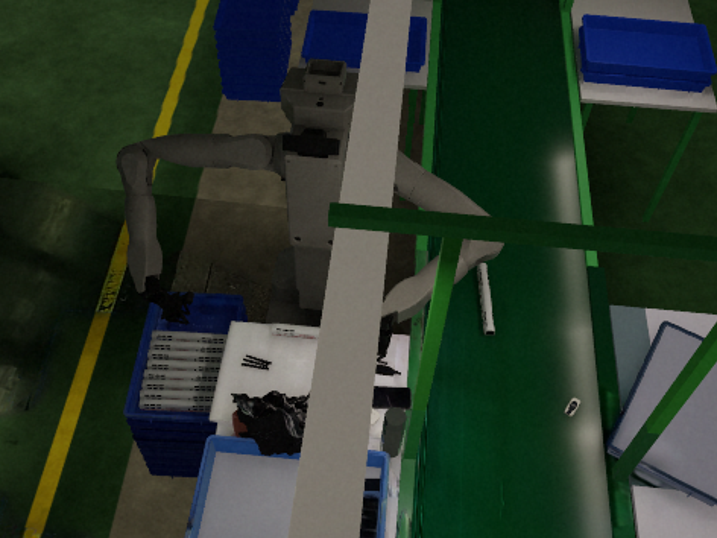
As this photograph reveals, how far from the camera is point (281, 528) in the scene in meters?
2.21

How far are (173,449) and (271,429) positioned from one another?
2.631ft

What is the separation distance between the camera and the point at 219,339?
292.4cm

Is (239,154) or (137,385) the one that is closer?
(239,154)

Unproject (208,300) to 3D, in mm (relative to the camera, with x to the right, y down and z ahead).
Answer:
(-597, 124, 3036)

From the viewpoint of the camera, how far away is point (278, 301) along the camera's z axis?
3.41 metres

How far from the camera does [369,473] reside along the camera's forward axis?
232.2 centimetres

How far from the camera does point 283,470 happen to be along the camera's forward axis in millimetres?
2319

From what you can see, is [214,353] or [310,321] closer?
[214,353]

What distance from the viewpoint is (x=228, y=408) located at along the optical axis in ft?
8.00

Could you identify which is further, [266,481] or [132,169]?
[132,169]

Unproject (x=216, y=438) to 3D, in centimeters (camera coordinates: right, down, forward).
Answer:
(-43.3, 51.7, 230.4)

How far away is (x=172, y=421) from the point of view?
280.0 cm

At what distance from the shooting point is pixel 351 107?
2.46 meters

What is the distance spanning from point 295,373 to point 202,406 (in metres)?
0.44

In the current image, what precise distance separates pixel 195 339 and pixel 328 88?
1.10 metres

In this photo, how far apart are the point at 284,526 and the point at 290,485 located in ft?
0.42
